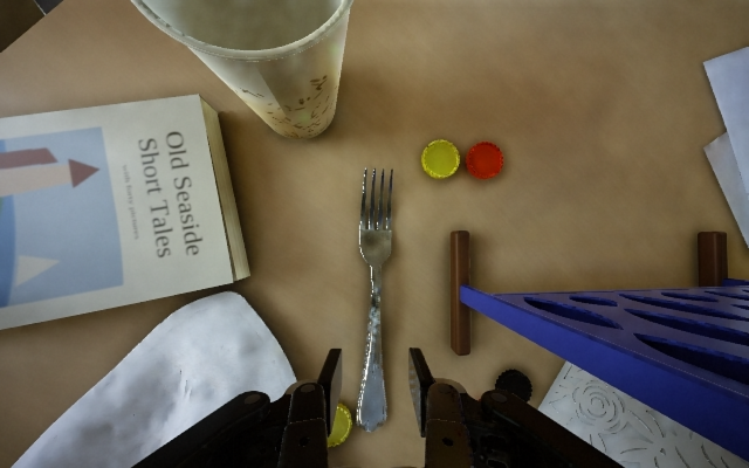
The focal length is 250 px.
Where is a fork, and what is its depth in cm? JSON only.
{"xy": [376, 241], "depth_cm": 19.9}
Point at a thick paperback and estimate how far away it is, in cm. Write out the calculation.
Pixel: (126, 194)
Opposite edges: (88, 107), (125, 305)
Span in pixels = sqrt((125 - 88)^2 + (305 - 107)^2) = 201 px
Actual span: about 12.9 cm
Distance = focal length * actual span / span in pixels = 250 * 12.9 / 201 = 16.0 cm
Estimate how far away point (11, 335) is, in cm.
17.2
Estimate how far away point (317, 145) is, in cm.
19.9
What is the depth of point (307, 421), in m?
0.071
